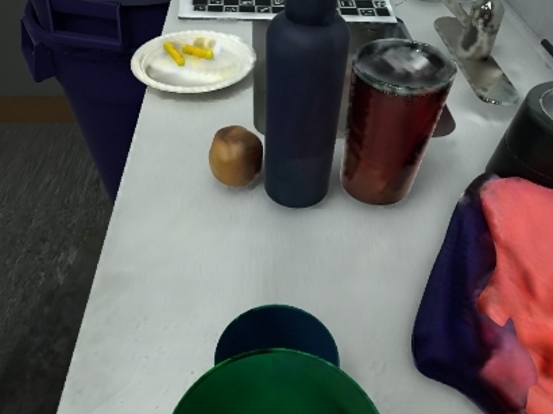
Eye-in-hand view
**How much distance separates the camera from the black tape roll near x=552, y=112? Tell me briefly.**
20.1 inches from the camera.

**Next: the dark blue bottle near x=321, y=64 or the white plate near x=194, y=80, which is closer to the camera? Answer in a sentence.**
The nearer one is the dark blue bottle.

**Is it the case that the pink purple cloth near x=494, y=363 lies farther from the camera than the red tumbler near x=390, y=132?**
no

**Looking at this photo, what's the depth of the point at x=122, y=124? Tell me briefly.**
Depth: 51.1 inches.

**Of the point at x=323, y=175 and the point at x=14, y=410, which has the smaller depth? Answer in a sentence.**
The closer one is the point at x=323, y=175.

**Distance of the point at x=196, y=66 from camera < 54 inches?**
yes

